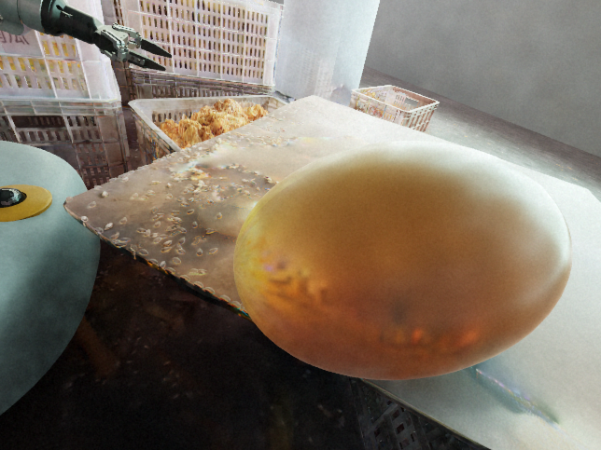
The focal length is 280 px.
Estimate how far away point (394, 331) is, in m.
0.19
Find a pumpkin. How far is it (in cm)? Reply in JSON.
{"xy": [464, 293], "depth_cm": 18.8}
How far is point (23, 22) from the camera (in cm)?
47.3
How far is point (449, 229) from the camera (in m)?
0.19
